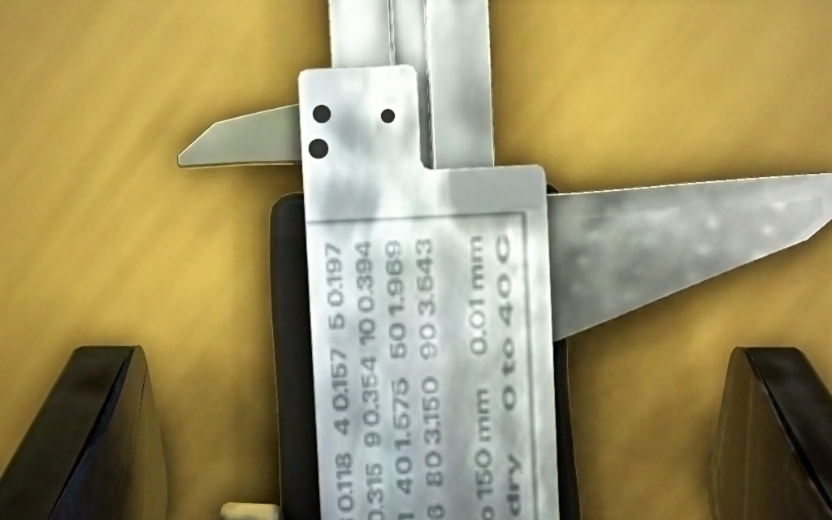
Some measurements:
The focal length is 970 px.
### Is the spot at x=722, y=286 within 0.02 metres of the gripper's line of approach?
No

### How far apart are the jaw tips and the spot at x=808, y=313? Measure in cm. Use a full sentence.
The spot at x=808, y=313 sits 4.3 centimetres from the gripper's fingertips.

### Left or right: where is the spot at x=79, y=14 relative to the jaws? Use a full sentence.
In the photo, the spot at x=79, y=14 is found to the left of the gripper.

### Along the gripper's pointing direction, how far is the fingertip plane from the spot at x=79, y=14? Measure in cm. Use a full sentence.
Depth-wise, along the approach, the spot at x=79, y=14 lies in front of the fingers by 1.8 centimetres.

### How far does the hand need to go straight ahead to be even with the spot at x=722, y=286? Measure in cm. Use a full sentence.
Along the gripper's pointing direction, the spot at x=722, y=286 lies ahead of the fingertips by 0.7 centimetres.

